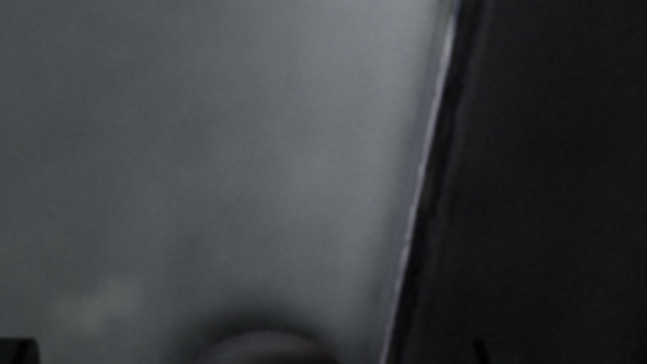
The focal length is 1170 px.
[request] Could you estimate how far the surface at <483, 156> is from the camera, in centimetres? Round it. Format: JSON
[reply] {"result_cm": 20}
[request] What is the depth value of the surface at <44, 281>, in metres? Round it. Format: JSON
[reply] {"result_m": 0.22}
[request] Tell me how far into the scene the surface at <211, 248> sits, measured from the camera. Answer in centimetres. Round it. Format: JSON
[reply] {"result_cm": 22}
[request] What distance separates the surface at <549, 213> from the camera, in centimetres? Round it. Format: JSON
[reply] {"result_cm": 20}
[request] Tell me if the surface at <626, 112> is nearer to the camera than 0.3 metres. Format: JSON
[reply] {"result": true}
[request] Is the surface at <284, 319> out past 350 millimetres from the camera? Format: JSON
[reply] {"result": false}
